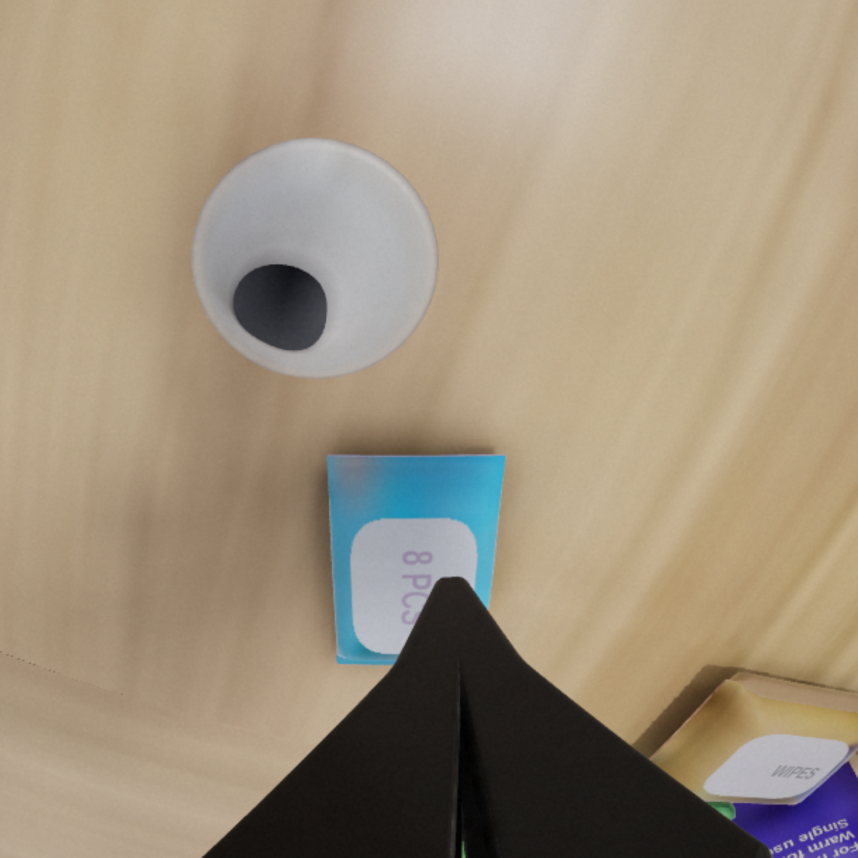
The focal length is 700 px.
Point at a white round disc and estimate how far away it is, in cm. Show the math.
Pixel: (297, 222)
Edges: (191, 258), (438, 258)
Apparent span = 438 - 191 = 247 px
Actual span ~ 6.8 cm
Distance = focal length * actual span / apparent span = 700 * 6.8 / 247 = 19.3 cm
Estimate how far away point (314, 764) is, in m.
0.055
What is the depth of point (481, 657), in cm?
7.7
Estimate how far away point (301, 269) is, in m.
0.183
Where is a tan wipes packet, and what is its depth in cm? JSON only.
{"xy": [778, 746], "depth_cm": 25.7}
